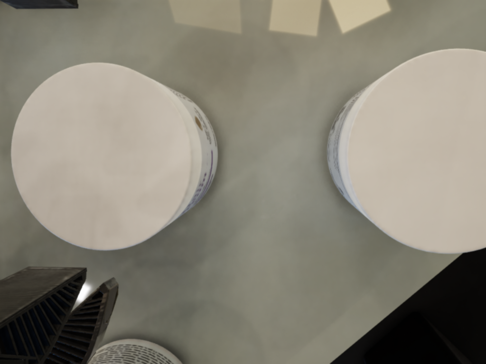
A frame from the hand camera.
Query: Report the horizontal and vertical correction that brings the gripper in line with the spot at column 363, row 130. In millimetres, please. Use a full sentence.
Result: The end effector points straight at the spot at column 363, row 130 after shifting 134mm right and 12mm up.
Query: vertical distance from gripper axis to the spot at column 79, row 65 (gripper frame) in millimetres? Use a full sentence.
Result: Seen from the wrist camera, the spot at column 79, row 65 sits off the gripper axis vertically, at 46mm up.
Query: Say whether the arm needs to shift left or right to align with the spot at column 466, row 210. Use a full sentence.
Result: In the photo, the spot at column 466, row 210 is found to the right of the gripper.
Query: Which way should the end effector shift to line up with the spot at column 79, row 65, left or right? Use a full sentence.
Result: Measured against the claw, the spot at column 79, row 65 lies left.
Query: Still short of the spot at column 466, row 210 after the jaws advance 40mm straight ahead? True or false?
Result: false
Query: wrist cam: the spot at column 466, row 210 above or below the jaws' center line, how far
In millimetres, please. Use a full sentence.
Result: The up/down move of the end effector in its own frame that lines it up with the spot at column 466, row 210 is 28mm down.
